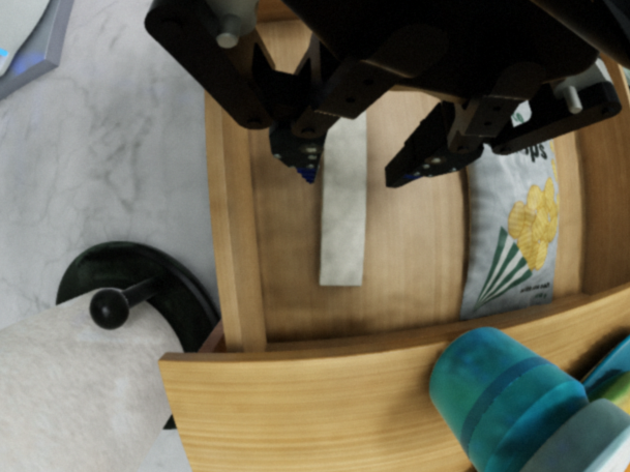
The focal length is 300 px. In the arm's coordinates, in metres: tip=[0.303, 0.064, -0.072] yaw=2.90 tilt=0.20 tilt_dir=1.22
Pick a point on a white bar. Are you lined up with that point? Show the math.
White bar: at (350, 205)
Spot straight below the gripper: (346, 177)
Offset right in the image: about 0.003 m
Offset up in the image: about -0.019 m
Image right, in the arm's axes = (cos(yaw), sin(yaw)) = (cos(2.90), sin(2.90)) = (-0.971, 0.239)
Image up, in the arm's axes = (-sin(yaw), cos(yaw)) = (-0.239, -0.971)
Move = offset right * image right + offset up * image up = 0.003 * (-0.971, 0.239) + (-0.019) * (-0.239, -0.971) = (0.002, 0.019) m
New position = tip + move = (0.303, 0.064) + (0.002, 0.019) = (0.305, 0.083) m
Distance to move = sqrt(0.002^2 + 0.019^2) = 0.019 m
Lined up (within 0.02 m)? 0.019 < 0.02, so yes
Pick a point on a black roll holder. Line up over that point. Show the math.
Black roll holder: at (192, 308)
Spot straight below the gripper: (346, 177)
Offset right in the image: about -0.120 m
Offset up in the image: about -0.109 m
Image right, in the arm's axes = (cos(yaw), sin(yaw)) = (cos(2.90), sin(2.90)) = (-0.971, 0.239)
Image up, in the arm's axes = (-sin(yaw), cos(yaw)) = (-0.239, -0.971)
Move = offset right * image right + offset up * image up = -0.120 * (-0.971, 0.239) + (-0.109) * (-0.239, -0.971) = (0.143, 0.077) m
New position = tip + move = (0.303, 0.064) + (0.143, 0.077) = (0.446, 0.141) m
Distance to move = sqrt(0.143^2 + 0.077^2) = 0.162 m
Already lined up (within 0.02 m)? 0.162 >= 0.02, so no
